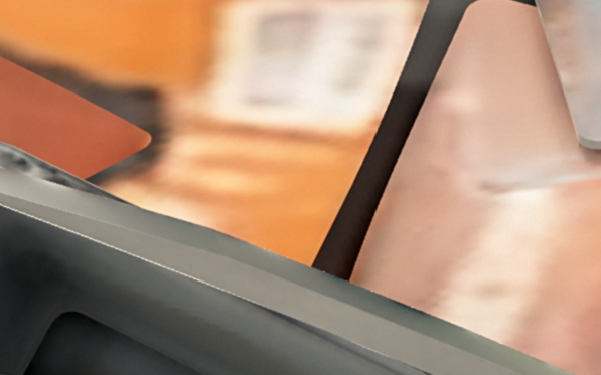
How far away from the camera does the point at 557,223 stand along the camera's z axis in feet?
1.916

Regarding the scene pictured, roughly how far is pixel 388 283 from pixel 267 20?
0.044 meters

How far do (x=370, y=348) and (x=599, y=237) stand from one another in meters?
0.153

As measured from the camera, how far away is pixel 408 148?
1.934 ft

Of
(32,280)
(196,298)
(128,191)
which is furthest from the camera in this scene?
(128,191)

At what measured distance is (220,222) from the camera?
0.581 m

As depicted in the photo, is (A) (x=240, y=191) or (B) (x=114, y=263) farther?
(A) (x=240, y=191)

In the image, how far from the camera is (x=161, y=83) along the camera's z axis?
23.23 inches

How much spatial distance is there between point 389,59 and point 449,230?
0.027 meters

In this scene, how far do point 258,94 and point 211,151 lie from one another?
0.037 feet

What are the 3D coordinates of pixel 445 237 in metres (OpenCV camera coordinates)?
(0.021, 0.007, 0.584)

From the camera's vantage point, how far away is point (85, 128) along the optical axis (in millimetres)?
597

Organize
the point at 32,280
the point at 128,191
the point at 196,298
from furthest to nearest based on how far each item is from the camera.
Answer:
the point at 128,191 > the point at 32,280 > the point at 196,298

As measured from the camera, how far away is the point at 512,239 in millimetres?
583

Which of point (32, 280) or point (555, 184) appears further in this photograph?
point (555, 184)

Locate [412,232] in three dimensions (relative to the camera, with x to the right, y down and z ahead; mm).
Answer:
(16, 7, 584)

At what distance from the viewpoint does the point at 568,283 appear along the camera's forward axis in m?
0.580

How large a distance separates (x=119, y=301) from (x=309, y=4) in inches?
2.84

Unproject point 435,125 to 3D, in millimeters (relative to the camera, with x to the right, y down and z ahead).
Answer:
(20, -9, 591)

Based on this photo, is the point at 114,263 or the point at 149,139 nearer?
the point at 114,263

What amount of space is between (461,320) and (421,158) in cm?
2.6

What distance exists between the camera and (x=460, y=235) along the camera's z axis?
584 mm

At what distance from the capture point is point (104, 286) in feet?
1.761
